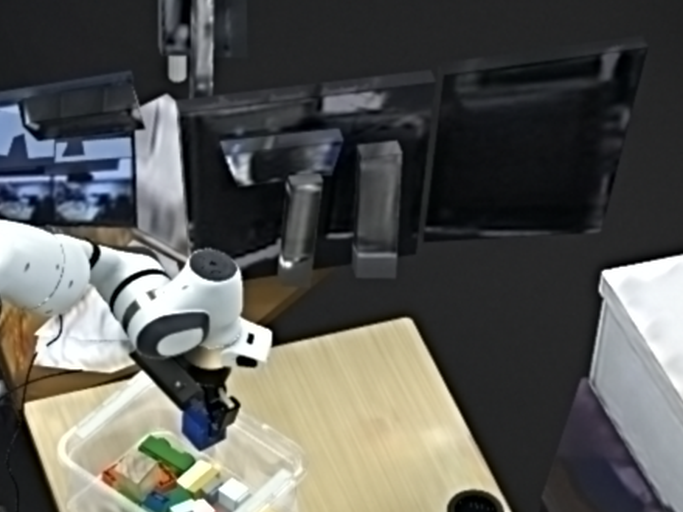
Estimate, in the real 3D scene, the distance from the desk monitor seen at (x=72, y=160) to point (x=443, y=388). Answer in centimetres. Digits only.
72
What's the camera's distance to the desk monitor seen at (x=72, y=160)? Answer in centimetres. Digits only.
412
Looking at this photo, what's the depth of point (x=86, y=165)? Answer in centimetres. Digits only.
414
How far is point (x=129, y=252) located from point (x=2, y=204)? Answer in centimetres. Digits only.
63
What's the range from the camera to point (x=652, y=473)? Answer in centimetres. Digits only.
415
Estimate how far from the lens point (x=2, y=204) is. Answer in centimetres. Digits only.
415
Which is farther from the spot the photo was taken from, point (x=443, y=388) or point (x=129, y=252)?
point (x=443, y=388)
